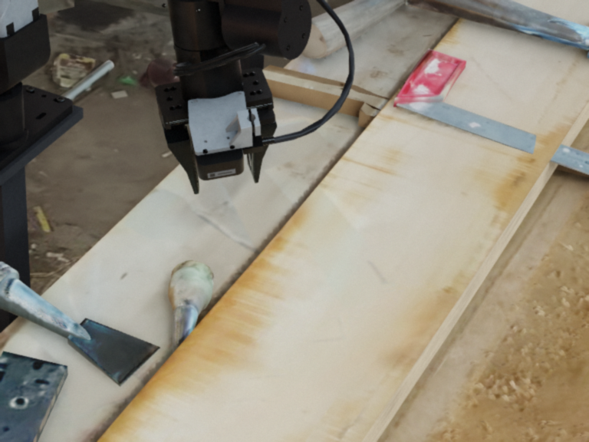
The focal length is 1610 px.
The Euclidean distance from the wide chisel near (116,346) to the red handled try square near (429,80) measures 0.5 m.
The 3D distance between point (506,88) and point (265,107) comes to 0.4 m.
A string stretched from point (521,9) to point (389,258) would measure 0.5 m.
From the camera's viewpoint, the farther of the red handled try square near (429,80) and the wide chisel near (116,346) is the red handled try square.
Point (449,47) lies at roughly 1.9 m from the camera.
